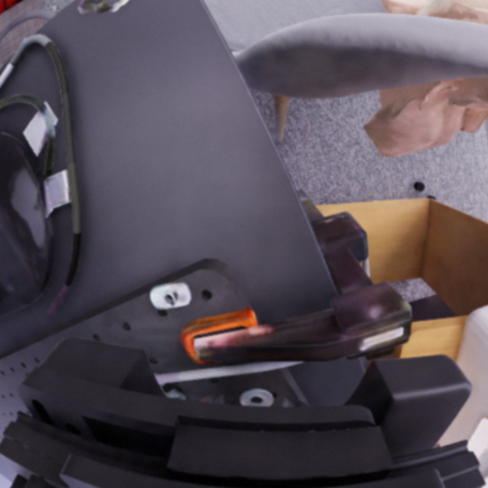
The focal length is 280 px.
[INFO] the surface at <328, 398> gripper-relative location (m; count right and up and forward as positive): (+0.05, -0.03, +0.02)
[INFO] lateral correction for the surface at <394, 53> (m; count right as positive): +0.06
